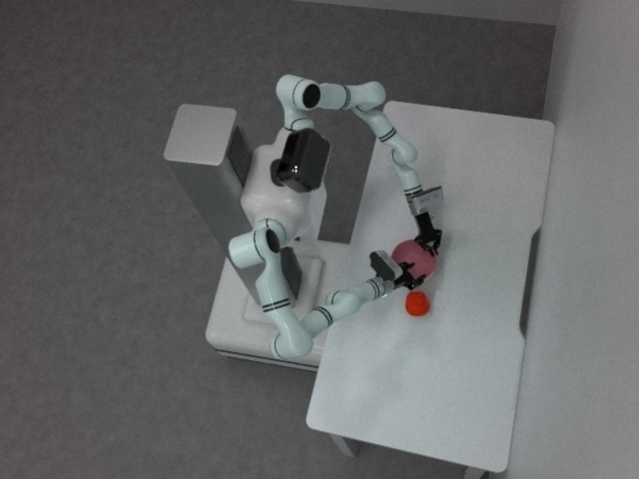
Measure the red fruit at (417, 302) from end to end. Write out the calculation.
True size: about 7.9 cm
Edges: (417, 291), (417, 316)
Size in the image = 316 - 291 = 25 px
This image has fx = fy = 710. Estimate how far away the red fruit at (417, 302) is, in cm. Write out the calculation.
Distance = focal length * true size / size in the image = 710 * 7.9 / 25 = 224.4 cm
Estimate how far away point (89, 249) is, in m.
3.36
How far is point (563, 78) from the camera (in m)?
2.50
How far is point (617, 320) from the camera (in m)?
0.92
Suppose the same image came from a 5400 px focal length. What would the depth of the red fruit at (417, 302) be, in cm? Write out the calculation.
Distance = focal length * true size / size in the image = 5400 * 7.9 / 25 = 1706.4 cm
